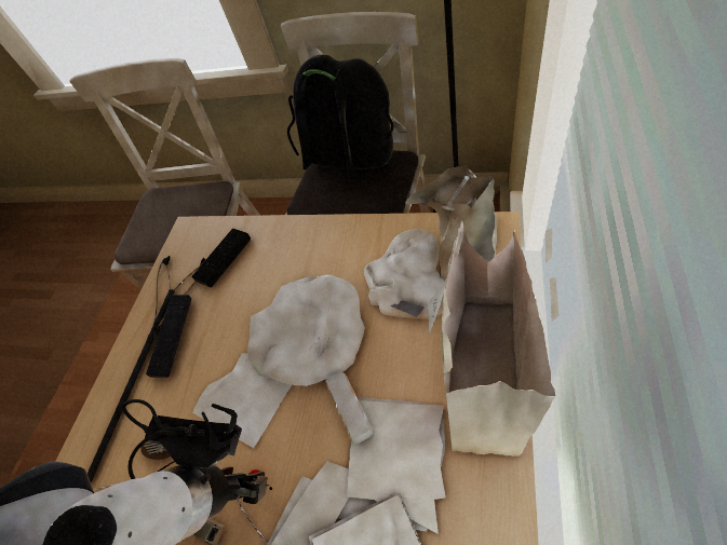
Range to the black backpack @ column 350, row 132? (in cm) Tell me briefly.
Estimated at 140.6 cm.
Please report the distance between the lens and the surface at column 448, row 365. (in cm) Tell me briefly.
Depth: 52.9 cm.
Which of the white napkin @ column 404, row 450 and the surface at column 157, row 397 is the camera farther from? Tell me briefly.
The surface at column 157, row 397 is further.
